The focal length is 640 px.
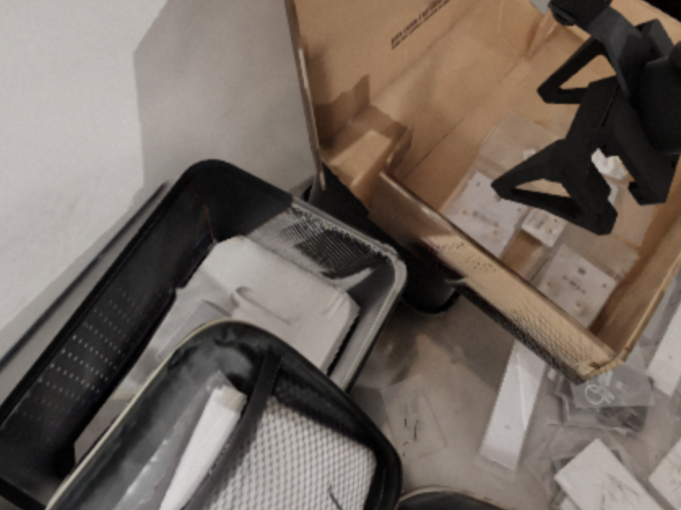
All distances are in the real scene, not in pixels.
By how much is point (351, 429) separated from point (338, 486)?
3.7 cm

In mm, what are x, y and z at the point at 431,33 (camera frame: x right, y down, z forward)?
(84, -205, 576)

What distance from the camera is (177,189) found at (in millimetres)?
519

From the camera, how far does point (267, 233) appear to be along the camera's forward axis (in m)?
0.582

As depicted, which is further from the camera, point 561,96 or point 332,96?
point 332,96

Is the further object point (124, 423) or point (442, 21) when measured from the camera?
point (442, 21)

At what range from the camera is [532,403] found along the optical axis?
0.596 meters

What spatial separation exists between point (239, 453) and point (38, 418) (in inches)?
7.25

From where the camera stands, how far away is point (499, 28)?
2.034ft

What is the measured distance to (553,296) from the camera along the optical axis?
0.516 m

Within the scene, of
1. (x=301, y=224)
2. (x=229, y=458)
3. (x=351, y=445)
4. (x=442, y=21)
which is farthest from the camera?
(x=442, y=21)

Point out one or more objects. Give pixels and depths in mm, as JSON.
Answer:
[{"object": "white jewelry card", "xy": [600, 462], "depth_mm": 575}]

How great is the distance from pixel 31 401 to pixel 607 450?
1.555 ft

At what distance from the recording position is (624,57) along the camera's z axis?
353mm

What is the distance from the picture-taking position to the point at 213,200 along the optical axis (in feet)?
1.877

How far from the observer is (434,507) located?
1.793 feet

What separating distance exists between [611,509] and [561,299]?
0.628 feet

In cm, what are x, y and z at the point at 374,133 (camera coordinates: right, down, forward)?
(2.9, -10.5, 54.7)
